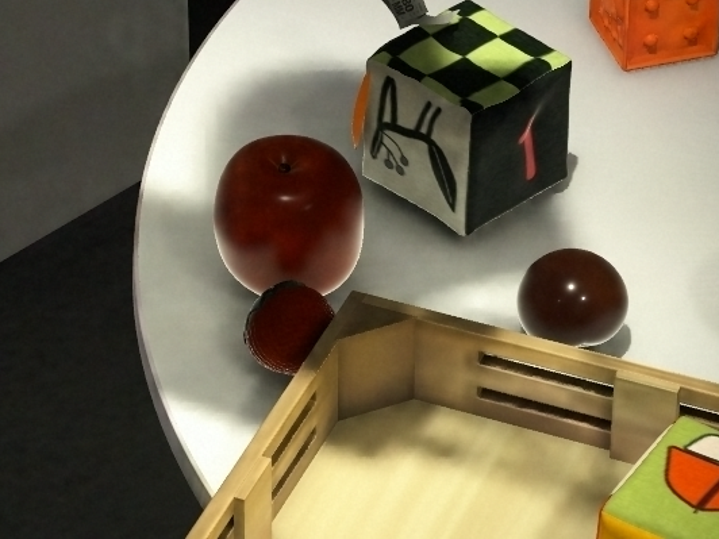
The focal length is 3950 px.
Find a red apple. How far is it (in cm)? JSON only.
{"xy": [269, 228], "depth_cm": 190.3}
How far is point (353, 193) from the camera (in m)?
1.921
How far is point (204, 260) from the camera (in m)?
1.981
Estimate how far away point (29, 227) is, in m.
3.180
